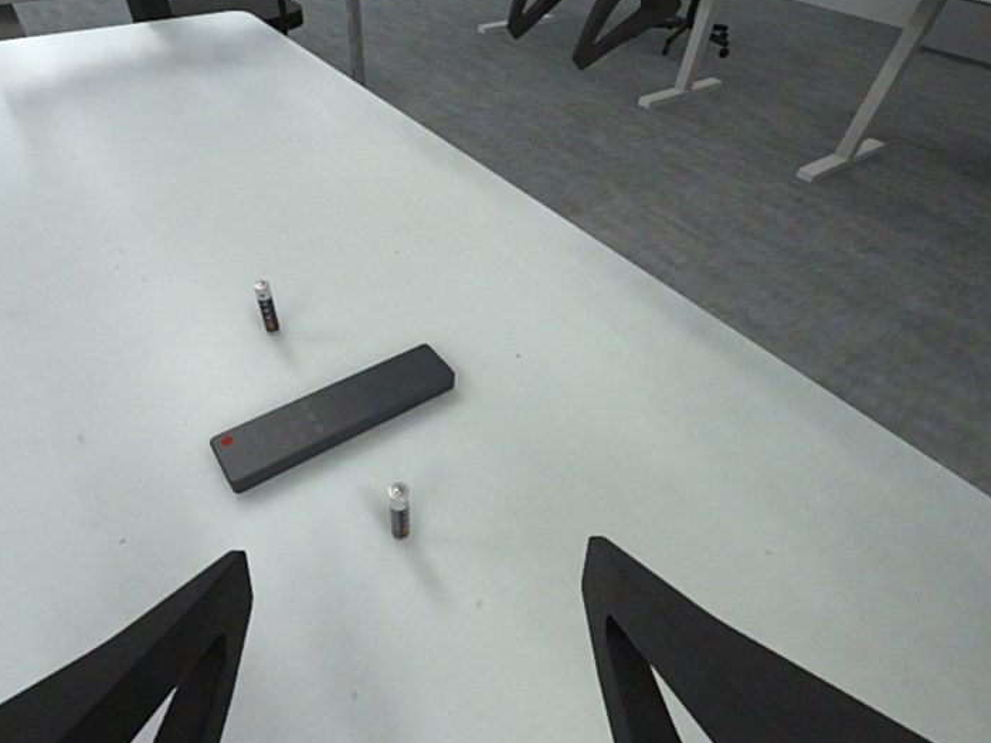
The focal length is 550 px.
What would a ruler say the dark grey remote control is, lengthwise? I need it in centimetres. Return JSON.
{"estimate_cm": 15.0}
